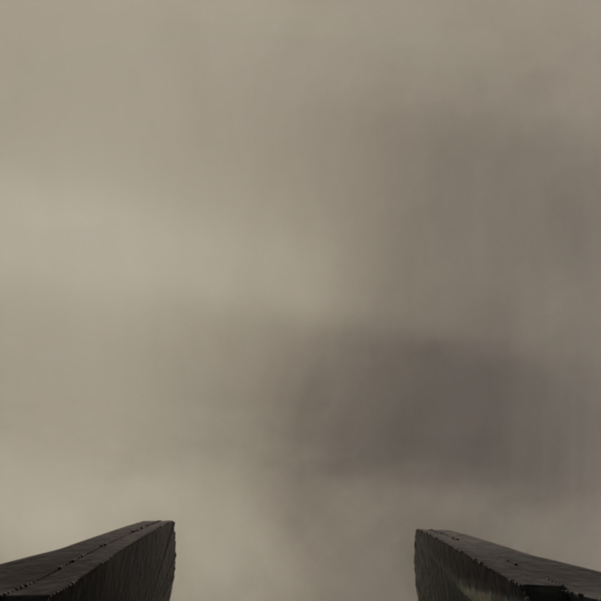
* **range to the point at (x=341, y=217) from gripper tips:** 8.5 centimeters
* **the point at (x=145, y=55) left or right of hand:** Left
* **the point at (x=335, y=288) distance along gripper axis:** 7.0 centimeters
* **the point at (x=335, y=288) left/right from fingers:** Right by 1.1 centimeters
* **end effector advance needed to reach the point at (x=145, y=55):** 9.8 centimeters
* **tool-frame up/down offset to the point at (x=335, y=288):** Up by 1.3 centimeters
